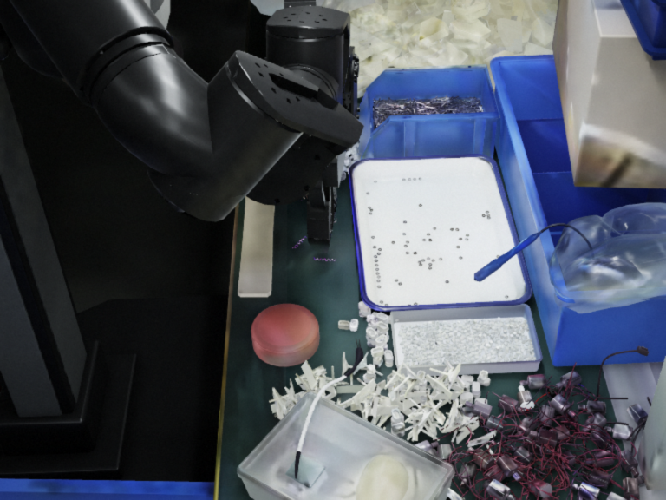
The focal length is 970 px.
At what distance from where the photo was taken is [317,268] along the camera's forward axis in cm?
124.8

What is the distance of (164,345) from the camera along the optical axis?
5.811ft

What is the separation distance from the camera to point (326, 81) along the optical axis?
3.052 feet

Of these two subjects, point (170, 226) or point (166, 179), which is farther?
point (170, 226)

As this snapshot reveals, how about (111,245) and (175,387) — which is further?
(111,245)

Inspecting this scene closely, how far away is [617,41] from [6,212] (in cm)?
77.3

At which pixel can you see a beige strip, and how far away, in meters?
[258,244], 1.277 meters

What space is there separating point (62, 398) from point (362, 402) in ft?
2.084

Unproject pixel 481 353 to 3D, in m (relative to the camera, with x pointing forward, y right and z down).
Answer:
(1.130, 0.173, 0.120)

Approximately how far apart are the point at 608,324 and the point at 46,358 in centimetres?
81.7

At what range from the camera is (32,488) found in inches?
44.27

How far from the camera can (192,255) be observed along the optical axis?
2385 millimetres

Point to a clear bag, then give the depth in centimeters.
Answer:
(584,262), 99.0 centimeters

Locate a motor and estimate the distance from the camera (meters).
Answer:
(604, 444), 1.025 meters

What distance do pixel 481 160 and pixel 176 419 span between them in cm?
68.7

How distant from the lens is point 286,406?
41.78 inches

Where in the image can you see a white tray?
(473,188)

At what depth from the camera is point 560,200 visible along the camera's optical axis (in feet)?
4.084

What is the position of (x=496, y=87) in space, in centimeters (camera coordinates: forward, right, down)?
(132.6, 22.3, -22.2)

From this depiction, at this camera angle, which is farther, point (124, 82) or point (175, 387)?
point (175, 387)

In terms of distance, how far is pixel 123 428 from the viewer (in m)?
1.601
